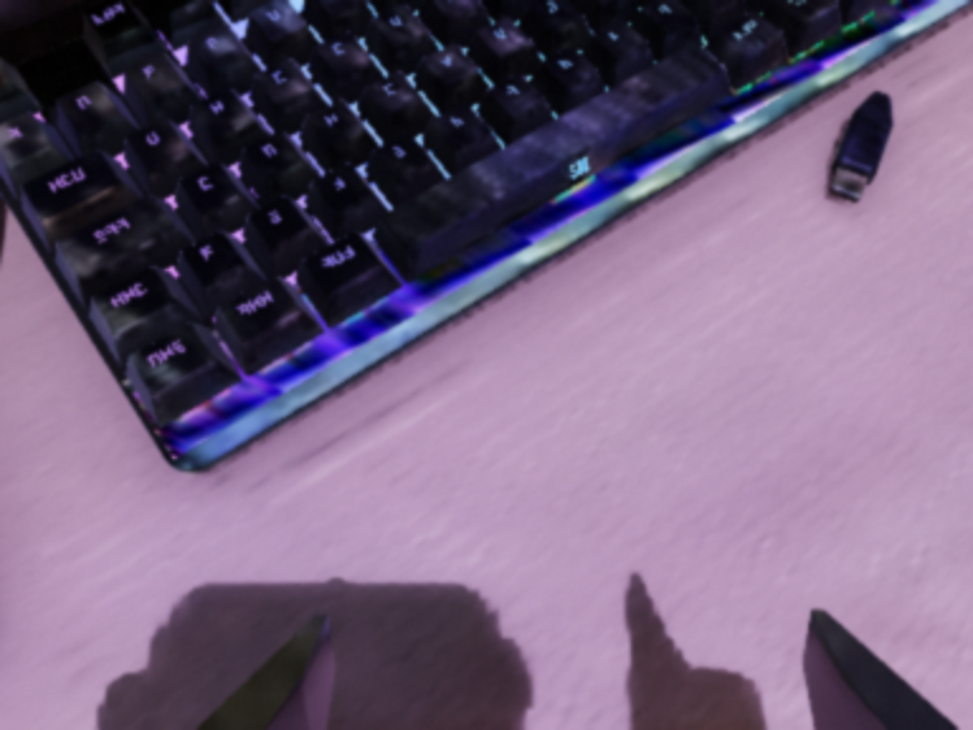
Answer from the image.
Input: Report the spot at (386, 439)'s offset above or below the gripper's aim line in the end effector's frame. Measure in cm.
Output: In the gripper frame, the vertical correction needed to align with the spot at (386, 439) is 3.3 centimetres down.
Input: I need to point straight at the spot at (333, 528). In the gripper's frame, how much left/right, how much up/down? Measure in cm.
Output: You'd move 5.8 centimetres to the left and 4.7 centimetres down.
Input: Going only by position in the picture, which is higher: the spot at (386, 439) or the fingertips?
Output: The spot at (386, 439) is higher in the picture.
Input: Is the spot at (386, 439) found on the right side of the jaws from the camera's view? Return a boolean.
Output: False
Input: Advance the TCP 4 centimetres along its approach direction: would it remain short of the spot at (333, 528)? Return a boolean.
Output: True
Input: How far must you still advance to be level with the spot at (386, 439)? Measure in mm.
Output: It's 111 millimetres.
